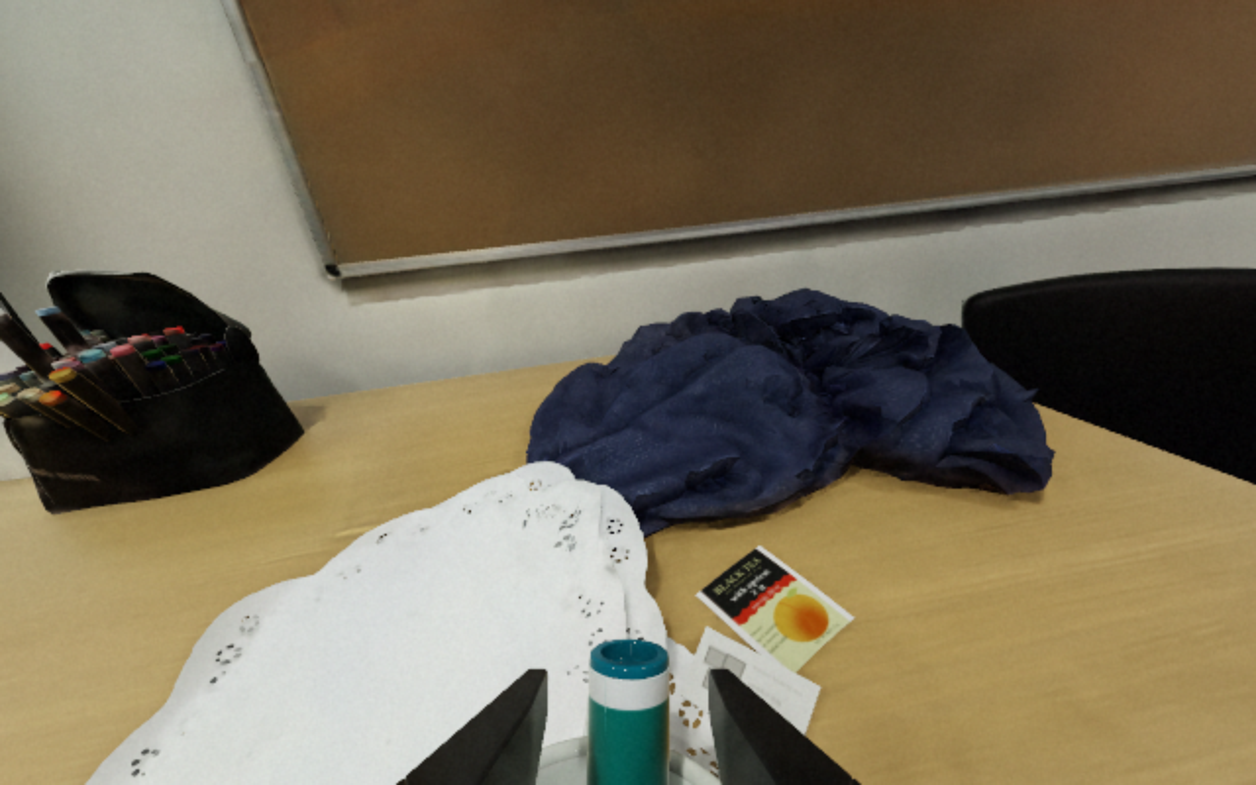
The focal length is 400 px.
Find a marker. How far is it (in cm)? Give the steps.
Location: (617, 705)
Endpoints: (587, 712), (669, 712)
Apparent span = 669 - 587 = 82 px
Real span: about 1.8 cm
Depth = focal length * real span / apparent span = 400 * 1.8 / 82 = 8.8 cm
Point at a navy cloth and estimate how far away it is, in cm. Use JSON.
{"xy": [774, 401], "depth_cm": 34.3}
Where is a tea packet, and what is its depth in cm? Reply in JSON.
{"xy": [766, 619], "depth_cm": 21.7}
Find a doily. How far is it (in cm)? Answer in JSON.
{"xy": [644, 611], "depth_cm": 21.1}
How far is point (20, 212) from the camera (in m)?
0.534
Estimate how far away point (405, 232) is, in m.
0.593
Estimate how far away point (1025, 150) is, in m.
0.685
